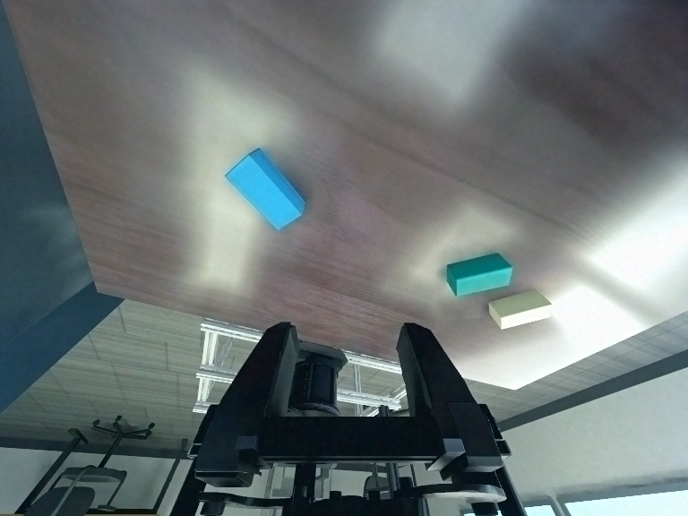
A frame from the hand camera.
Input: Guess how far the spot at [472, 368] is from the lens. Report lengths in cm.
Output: 41.8 cm
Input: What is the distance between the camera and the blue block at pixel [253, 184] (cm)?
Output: 16.7 cm
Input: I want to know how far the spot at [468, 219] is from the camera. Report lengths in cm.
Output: 22.1 cm
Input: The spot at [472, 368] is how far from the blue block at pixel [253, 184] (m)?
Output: 0.501 m
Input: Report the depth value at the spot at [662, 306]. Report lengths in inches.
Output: 12.3 in
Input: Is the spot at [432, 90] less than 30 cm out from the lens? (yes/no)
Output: Yes
